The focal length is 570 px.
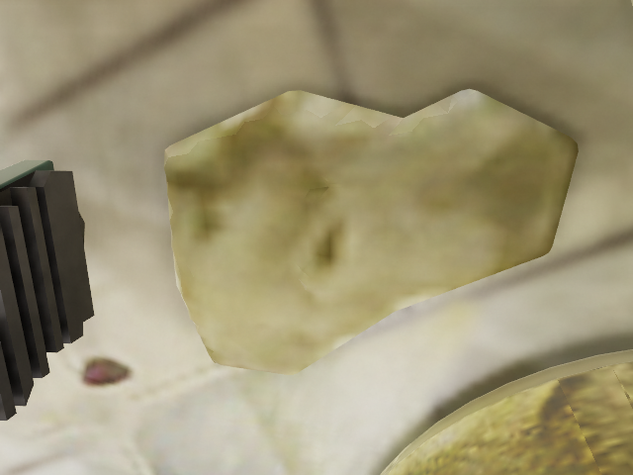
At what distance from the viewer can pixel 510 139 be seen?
8.9 centimetres

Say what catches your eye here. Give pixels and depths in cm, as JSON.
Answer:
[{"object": "flat olive scrap", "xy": [262, 209], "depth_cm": 9.4}]

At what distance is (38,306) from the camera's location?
7.3cm

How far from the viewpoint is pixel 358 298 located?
4.13 inches

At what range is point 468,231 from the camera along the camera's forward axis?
97 millimetres

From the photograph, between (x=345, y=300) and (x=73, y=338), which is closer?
(x=73, y=338)

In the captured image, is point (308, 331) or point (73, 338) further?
point (308, 331)

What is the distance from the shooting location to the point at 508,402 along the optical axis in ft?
0.349

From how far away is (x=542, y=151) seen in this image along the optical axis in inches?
3.53

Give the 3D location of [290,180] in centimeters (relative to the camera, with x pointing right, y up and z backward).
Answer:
(-0.4, 0.9, -9.1)

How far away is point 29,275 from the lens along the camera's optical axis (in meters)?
0.068

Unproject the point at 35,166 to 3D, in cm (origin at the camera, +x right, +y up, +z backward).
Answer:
(-3.8, 0.9, -7.6)

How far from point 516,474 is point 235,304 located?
5.5cm

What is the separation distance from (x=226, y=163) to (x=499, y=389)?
7.0cm

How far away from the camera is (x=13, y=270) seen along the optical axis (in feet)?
0.218

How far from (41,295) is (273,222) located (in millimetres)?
37

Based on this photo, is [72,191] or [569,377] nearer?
[72,191]
